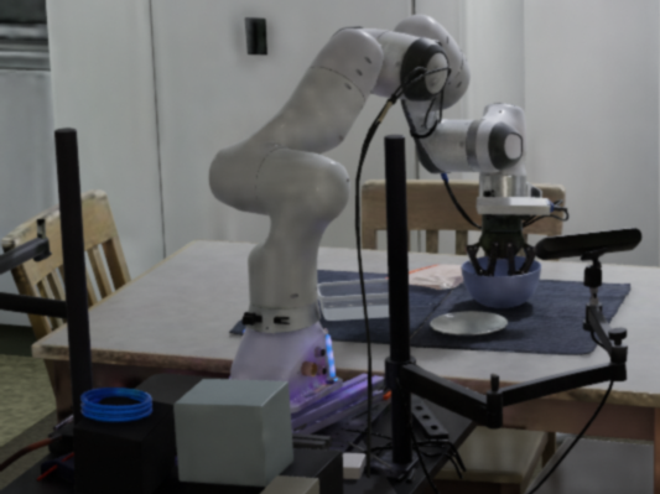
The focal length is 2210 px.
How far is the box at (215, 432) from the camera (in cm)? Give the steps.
Real span ~ 16.5 cm
Edge pixels: (175, 432), (291, 432)
Span in pixels = 291 - 175 = 116 px
Depth = focal length * real span / span in pixels = 2210 * 16.5 / 116 = 314.4 cm
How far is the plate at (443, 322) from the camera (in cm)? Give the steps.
Real span ~ 13.8 cm
Edge pixels: (430, 323), (507, 323)
Span in pixels = 507 - 430 = 77 px
Depth = focal length * real span / span in pixels = 2210 * 13.8 / 77 = 396.1 cm
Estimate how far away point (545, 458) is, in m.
4.535
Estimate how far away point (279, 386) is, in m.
3.091
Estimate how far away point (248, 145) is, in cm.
350.5
